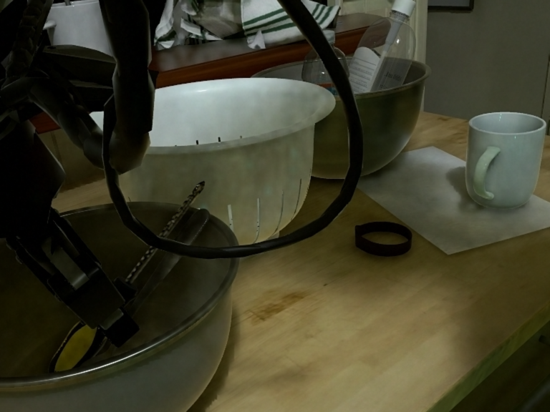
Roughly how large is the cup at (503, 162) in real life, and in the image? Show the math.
Real size ≈ 12.1 cm
Edge pixels: (499, 208), (508, 112)
Apparent size = √((508 − 499)² + (208 − 112)²) = 96 px
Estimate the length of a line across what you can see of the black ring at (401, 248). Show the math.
Real size ≈ 5.9 cm
Edge pixels: (355, 239), (411, 239)
Apparent size = 411 − 355 = 56 px
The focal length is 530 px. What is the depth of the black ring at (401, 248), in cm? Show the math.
Distance = focal length × real size / apparent size = 530 × 5.9 / 56 = 55.8 cm
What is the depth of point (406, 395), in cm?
38.9
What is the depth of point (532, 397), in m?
0.502
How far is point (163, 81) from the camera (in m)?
0.749
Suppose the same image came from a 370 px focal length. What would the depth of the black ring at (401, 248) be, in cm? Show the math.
Distance = focal length × real size / apparent size = 370 × 5.9 / 56 = 39.0 cm
